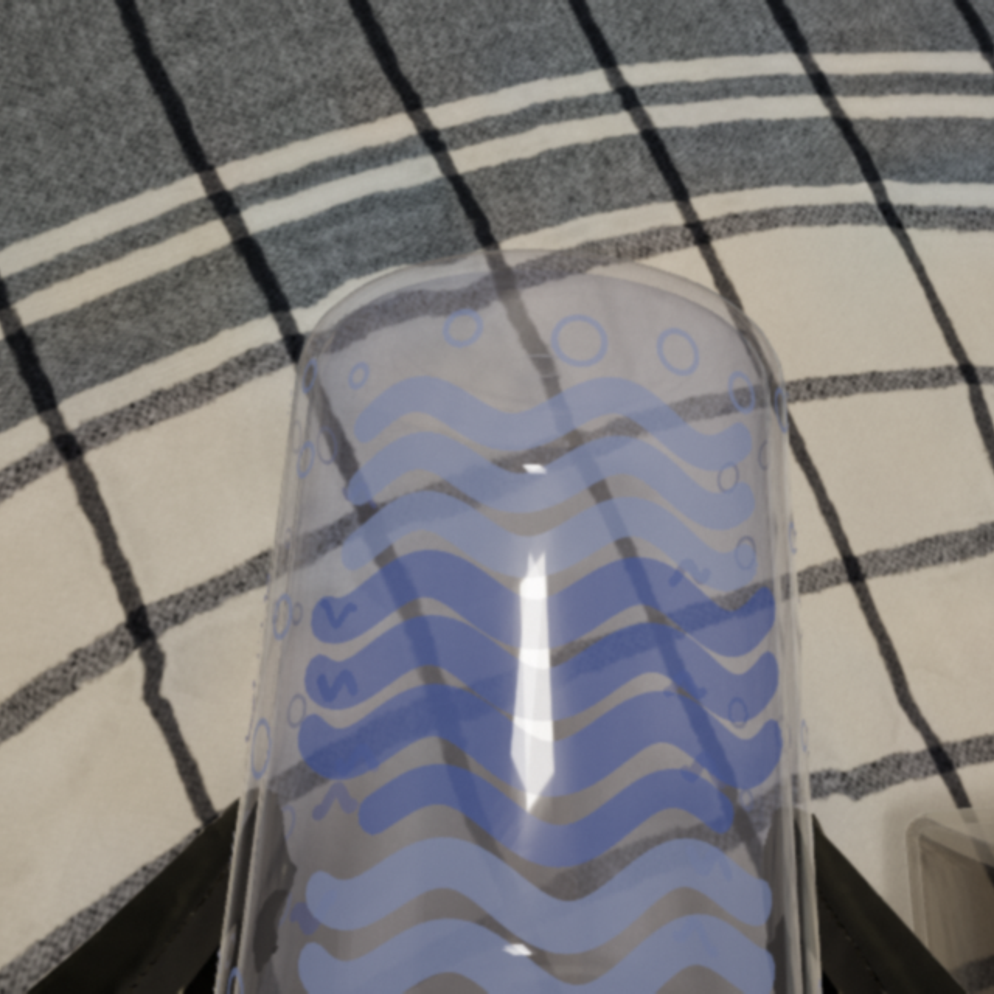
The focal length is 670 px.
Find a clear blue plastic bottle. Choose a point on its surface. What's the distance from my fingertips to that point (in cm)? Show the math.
Where the fingertips would meet: pixel (525, 828), depth ≈ 9.4 cm
Clear blue plastic bottle: pixel (576, 483), depth ≈ 6.3 cm
Ahead = object depth - fingertip depth = 6.3 - 9.4 = -3.1 cm
Right of the fingertips ≈ 0.6 cm
Down from the fingertips ≈ -4.8 cm
Distance = √(ahead² + right² + down²) = √((-3.1)² + 0.6² + (-4.8)²) = 5.7 cm
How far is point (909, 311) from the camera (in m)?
0.200
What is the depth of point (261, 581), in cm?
17.2
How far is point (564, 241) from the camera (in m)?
0.195
